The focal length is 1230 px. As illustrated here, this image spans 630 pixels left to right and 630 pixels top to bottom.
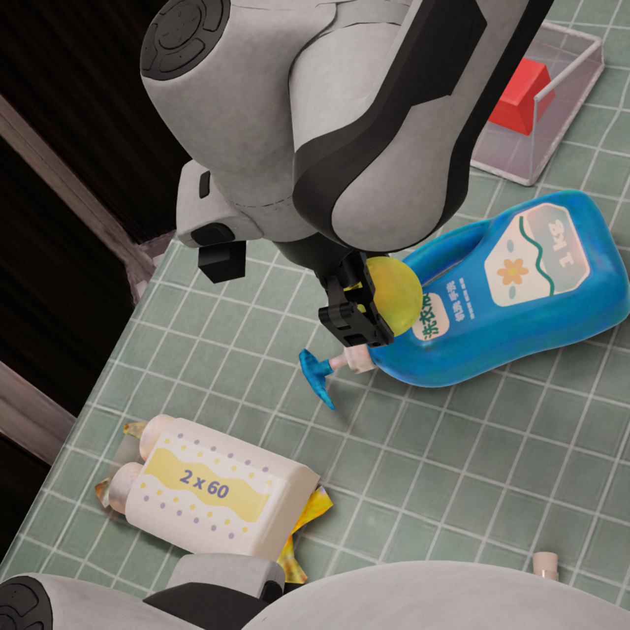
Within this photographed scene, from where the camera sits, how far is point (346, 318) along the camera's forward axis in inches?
34.79

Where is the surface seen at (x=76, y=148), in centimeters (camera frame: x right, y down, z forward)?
(-34.5, -24.0, 176.8)

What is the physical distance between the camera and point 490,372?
3.453 ft

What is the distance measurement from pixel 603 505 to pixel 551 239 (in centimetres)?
21.8

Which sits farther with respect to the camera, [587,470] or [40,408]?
[40,408]

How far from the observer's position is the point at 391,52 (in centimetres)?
63.5

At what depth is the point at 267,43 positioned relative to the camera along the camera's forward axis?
2.359ft

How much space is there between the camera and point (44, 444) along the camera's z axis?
4.582ft

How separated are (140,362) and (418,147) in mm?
602

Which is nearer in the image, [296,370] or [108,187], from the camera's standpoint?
[296,370]

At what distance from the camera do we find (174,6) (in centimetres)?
73.6

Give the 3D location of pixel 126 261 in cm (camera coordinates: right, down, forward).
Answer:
(-30.4, -8.7, 197.3)

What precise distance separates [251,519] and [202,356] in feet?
0.70

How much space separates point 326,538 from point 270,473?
73mm

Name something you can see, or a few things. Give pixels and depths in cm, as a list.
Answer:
- blue detergent pump bottle (556,275): 98.8 cm
- pinkish-beige stopper (550,557): 93.8 cm

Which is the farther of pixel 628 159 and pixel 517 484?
pixel 628 159

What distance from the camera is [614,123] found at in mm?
1128

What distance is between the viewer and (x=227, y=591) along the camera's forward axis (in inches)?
21.87
